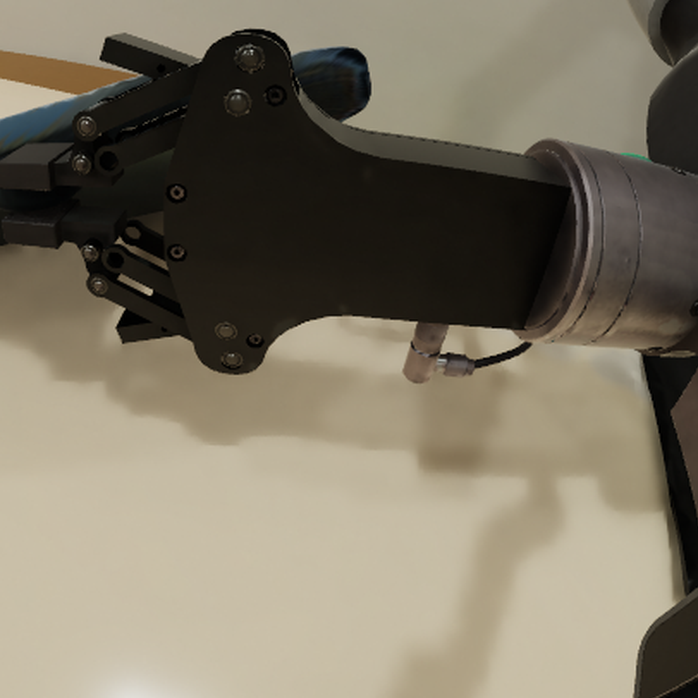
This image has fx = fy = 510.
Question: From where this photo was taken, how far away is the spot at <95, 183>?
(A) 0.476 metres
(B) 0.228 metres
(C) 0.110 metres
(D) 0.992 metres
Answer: C

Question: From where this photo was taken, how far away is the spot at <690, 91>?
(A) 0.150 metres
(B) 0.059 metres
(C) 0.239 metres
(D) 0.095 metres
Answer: A

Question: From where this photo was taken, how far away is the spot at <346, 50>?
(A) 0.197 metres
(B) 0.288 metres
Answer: A

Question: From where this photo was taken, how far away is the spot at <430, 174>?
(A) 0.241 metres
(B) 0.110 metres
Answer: B

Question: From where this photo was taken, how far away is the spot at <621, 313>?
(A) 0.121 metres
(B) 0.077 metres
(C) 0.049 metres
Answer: A

